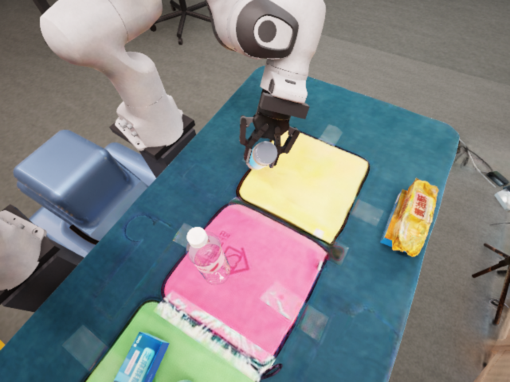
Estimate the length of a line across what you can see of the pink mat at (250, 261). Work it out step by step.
True size ~ 25.8 cm
Opposite edges: (219, 320), (273, 220)
Size in the image = sqrt((273 - 219)**2 + (320 - 220)**2) = 114 px
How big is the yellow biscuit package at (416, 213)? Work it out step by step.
True size ~ 17.4 cm
Opposite edges: (402, 251), (428, 183)
Size in the image = sqrt((428 - 402)**2 + (251 - 183)**2) = 73 px
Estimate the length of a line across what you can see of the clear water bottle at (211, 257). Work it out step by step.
True size ~ 5.5 cm
Opposite edges: (196, 268), (223, 251)
Size in the image = sqrt((223 - 196)**2 + (268 - 251)**2) = 32 px
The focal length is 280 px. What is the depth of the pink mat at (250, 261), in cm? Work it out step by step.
Distance from the camera = focal length * true size / size in the image = 280 * 25.8 / 114 = 63.4 cm
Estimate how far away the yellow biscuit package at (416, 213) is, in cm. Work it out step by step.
Distance from the camera = focal length * true size / size in the image = 280 * 17.4 / 73 = 66.7 cm
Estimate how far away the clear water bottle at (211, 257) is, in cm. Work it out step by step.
Distance from the camera = focal length * true size / size in the image = 280 * 5.5 / 32 = 48.1 cm
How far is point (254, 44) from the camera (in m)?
0.46
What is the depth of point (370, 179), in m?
0.75
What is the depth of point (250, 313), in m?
0.59
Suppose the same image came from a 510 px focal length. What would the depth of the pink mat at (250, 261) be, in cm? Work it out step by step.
Distance from the camera = focal length * true size / size in the image = 510 * 25.8 / 114 = 115.4 cm
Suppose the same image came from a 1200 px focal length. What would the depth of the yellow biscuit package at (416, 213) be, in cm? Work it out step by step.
Distance from the camera = focal length * true size / size in the image = 1200 * 17.4 / 73 = 286.0 cm
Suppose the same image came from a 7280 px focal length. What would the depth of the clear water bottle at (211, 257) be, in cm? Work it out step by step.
Distance from the camera = focal length * true size / size in the image = 7280 * 5.5 / 32 = 1251.2 cm
